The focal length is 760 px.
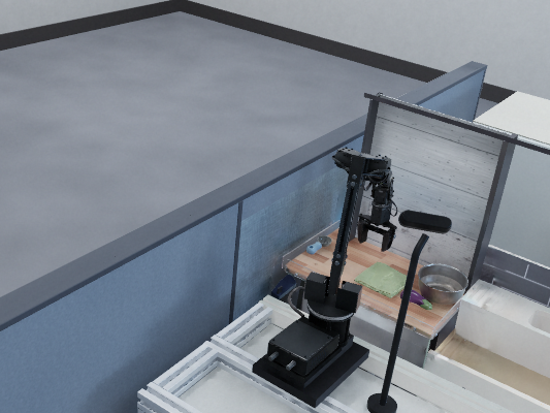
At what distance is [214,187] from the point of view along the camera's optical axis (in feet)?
10.854

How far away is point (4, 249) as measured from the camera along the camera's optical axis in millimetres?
2720

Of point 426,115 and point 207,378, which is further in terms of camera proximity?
point 426,115

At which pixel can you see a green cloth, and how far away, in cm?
(384, 284), 178.7 cm

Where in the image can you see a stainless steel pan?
(445, 277)

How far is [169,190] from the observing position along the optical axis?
324.3 centimetres

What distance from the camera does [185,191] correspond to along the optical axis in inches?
127.89

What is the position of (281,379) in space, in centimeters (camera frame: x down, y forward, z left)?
(33.1, 145.3, -1.2)

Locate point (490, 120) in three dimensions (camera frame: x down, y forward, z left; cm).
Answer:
(-26.3, 232.2, -65.7)

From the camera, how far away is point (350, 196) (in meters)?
1.446

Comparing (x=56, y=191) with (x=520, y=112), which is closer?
(x=520, y=112)

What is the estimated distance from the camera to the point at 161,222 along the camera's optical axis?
4.955ft

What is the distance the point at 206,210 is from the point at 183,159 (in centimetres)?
198.9

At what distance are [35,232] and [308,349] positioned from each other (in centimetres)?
171.8

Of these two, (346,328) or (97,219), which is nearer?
(346,328)

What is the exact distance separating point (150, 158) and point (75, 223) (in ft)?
2.210

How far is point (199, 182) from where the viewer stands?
10.954 ft

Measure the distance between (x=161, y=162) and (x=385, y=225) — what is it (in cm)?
191.1

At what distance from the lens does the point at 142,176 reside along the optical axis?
3.339 m
